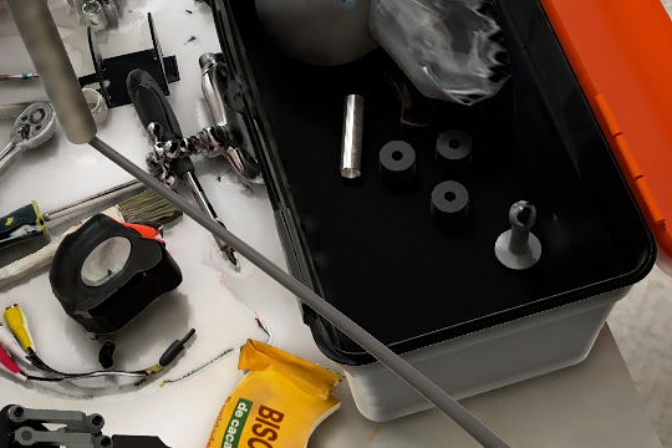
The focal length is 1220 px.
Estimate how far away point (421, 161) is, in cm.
94.3
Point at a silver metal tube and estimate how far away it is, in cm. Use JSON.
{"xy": [355, 115], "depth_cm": 94.7}
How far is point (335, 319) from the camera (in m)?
0.672
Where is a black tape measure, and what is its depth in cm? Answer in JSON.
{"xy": [91, 288], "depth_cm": 85.4}
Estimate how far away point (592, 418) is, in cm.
84.2
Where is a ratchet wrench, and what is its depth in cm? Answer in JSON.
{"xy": [40, 122], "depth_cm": 95.3}
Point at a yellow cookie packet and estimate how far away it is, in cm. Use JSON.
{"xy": [256, 410], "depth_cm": 82.5}
